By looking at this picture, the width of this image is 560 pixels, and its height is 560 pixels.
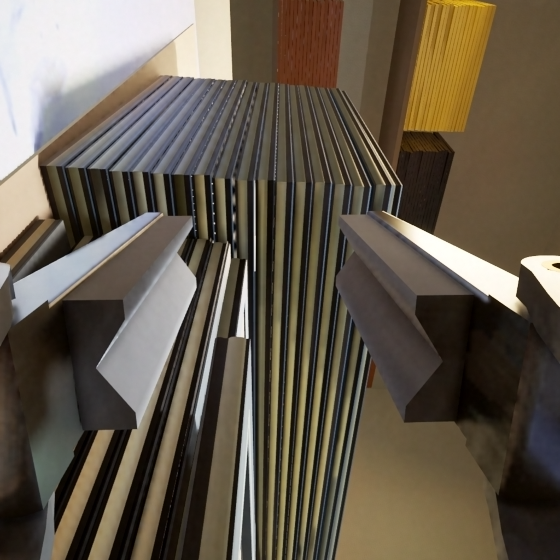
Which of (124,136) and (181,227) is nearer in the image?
(181,227)

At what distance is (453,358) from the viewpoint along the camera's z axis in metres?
0.061

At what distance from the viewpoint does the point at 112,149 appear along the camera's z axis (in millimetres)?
291

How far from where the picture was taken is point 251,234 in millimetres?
286

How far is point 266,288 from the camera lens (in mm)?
310

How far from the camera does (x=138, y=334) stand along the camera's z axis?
0.075 m

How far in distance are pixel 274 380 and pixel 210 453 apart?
247 millimetres

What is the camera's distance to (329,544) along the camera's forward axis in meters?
0.500

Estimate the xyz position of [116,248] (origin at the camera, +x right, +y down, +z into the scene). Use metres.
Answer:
(-0.029, -0.006, 0.079)

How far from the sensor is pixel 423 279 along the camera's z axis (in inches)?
2.53

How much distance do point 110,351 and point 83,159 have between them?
243 mm

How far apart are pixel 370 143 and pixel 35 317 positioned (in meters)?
0.342

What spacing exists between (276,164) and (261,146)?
0.120 ft

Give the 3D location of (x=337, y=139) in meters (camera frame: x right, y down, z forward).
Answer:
(0.044, -0.109, 0.351)

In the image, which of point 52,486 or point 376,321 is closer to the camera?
point 52,486

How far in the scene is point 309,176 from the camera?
0.901ft

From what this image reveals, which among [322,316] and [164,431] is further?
[322,316]
